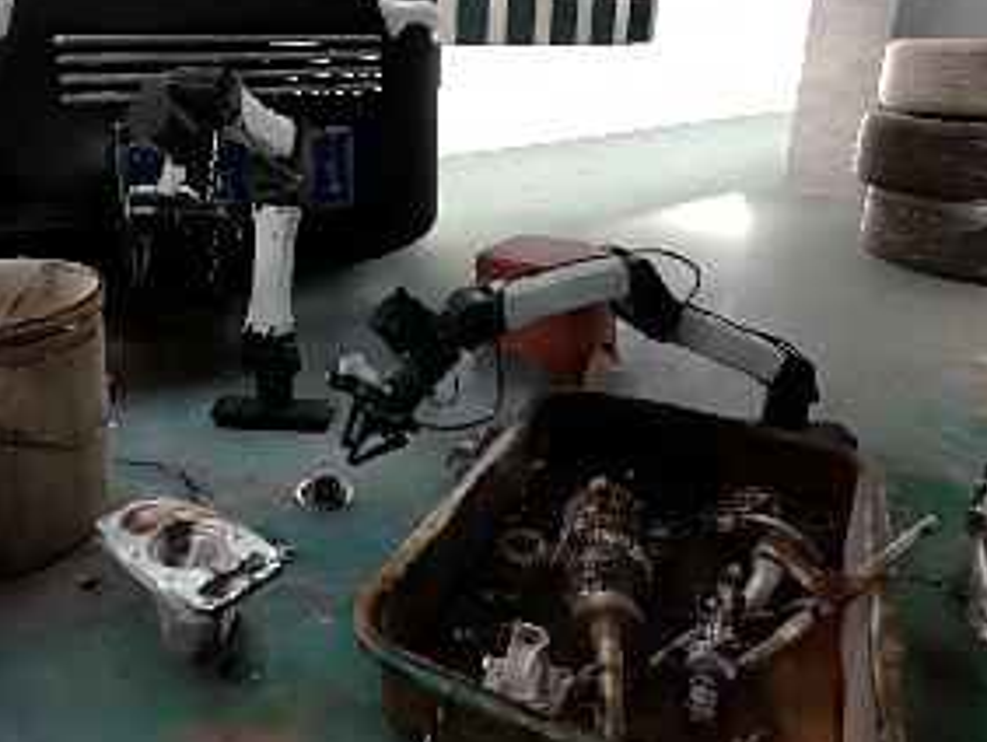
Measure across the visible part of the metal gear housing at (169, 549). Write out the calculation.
Real span ≈ 17.6 cm
Opposite edges: (124, 504), (241, 620)
Apparent span = sqrt((241 - 124)^2 + (620 - 504)^2) = 165 px
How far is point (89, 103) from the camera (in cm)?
127.8
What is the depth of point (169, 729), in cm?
73.5
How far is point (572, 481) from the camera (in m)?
1.138
